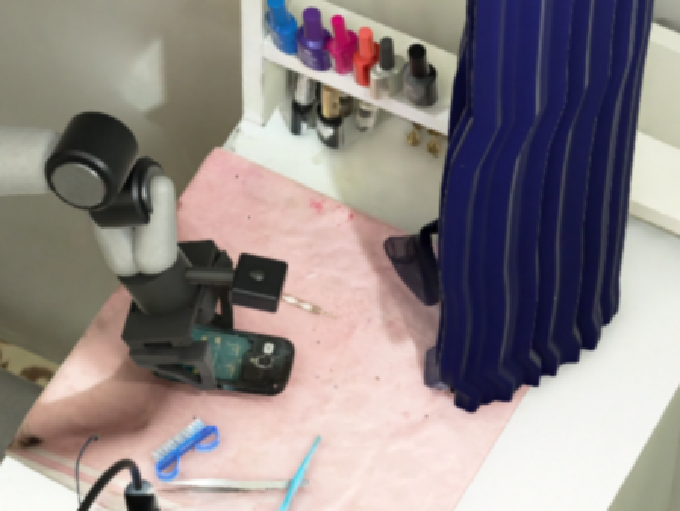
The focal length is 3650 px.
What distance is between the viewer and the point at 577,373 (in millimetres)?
3199

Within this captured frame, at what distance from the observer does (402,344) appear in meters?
3.21

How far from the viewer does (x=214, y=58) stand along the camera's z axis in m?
3.56

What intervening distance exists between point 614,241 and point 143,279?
407mm

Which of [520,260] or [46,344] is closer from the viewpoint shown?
[520,260]

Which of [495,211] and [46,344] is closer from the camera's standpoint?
[495,211]

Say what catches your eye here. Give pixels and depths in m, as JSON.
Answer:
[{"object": "dark blue curtain", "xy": [538, 53], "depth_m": 2.788}, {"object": "purple gel polish bottle", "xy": [315, 59], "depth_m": 3.224}, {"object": "dark grey polish bottle", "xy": [423, 88], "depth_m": 3.188}, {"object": "blue gel polish bottle", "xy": [283, 37], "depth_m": 3.223}]

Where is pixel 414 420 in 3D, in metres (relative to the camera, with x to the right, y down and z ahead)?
(0.064, 0.143, 3.165)

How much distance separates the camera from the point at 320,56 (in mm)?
3219

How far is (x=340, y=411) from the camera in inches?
124.81

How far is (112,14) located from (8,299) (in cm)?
62.4

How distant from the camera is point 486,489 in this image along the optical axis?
10.266 ft

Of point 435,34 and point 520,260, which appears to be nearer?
point 520,260

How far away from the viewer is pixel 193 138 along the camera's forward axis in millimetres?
3682

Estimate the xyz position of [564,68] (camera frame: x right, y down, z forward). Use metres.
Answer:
(0.174, -0.145, 2.826)

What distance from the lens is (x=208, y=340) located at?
3178mm

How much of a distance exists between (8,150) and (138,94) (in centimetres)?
68.1

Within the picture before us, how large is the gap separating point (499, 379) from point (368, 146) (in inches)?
12.21
